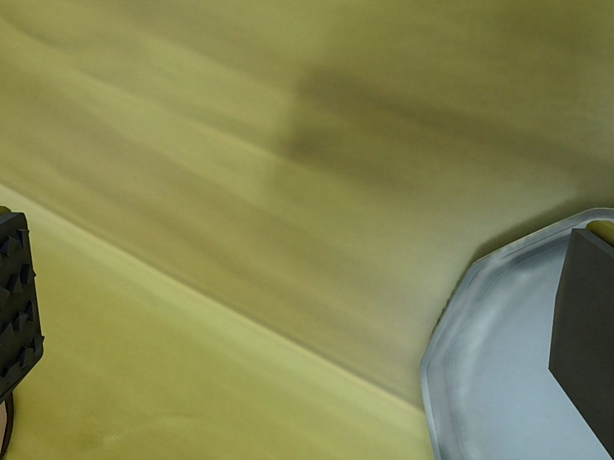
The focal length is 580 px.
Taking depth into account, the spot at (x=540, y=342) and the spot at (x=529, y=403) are two centimetres apart.
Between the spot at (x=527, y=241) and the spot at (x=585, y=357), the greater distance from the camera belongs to the spot at (x=527, y=241).
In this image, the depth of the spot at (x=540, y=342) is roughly seventeen centimetres.
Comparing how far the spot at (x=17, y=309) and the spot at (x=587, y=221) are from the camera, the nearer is the spot at (x=17, y=309).
